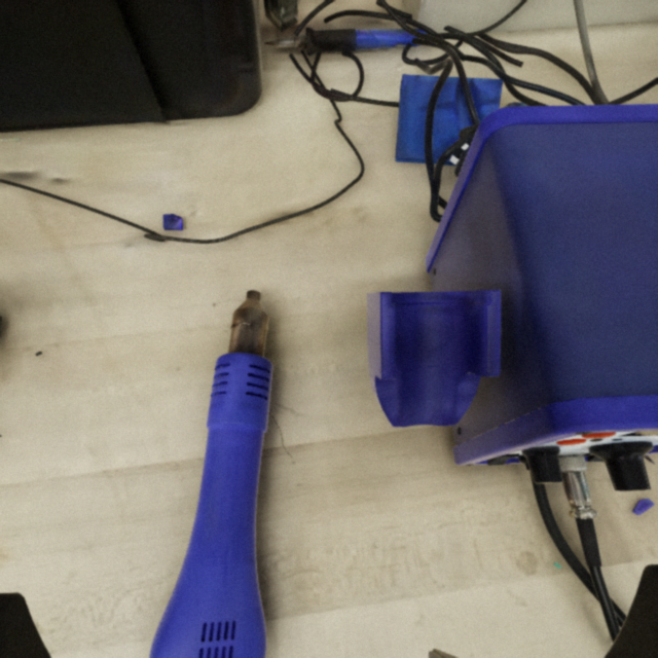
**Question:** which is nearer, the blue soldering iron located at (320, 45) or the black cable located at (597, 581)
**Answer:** black cable

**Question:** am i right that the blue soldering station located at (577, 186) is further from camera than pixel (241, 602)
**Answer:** no

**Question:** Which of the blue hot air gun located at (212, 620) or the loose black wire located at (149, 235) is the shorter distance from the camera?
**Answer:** blue hot air gun

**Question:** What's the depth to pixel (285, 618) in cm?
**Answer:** 23

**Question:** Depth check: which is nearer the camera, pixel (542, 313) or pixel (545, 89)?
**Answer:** pixel (542, 313)

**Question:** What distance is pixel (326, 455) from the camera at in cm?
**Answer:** 26

